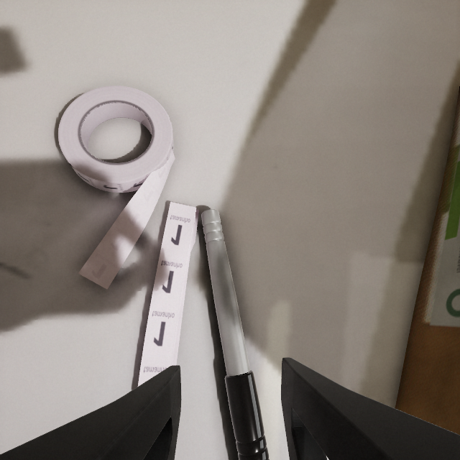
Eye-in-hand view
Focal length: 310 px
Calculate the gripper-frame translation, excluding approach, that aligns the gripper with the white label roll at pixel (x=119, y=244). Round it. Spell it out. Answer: Left: six centimetres, up: three centimetres.
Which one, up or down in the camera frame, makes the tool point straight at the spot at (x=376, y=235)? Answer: Up.
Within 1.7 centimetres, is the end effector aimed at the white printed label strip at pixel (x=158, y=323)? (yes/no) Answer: No.
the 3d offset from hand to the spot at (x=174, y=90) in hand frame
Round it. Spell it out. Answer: Left: four centimetres, up: twelve centimetres, forward: thirteen centimetres.
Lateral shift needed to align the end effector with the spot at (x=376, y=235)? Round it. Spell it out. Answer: Right: nine centimetres.
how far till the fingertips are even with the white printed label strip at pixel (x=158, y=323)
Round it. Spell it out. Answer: Six centimetres.
